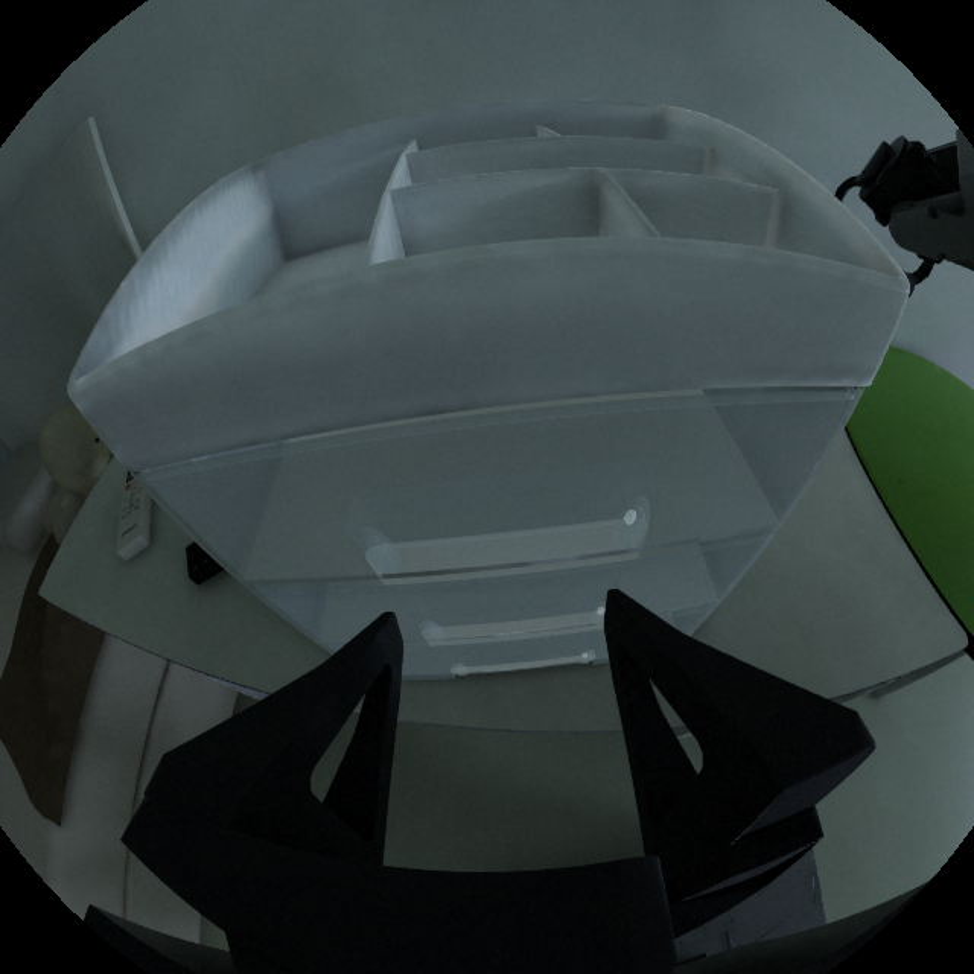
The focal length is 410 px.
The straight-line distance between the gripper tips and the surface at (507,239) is eleven centimetres.
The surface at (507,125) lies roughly twenty-one centimetres from the fingertips.
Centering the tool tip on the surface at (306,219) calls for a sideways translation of ten centimetres left.
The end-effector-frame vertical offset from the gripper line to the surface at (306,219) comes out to thirteen centimetres up.
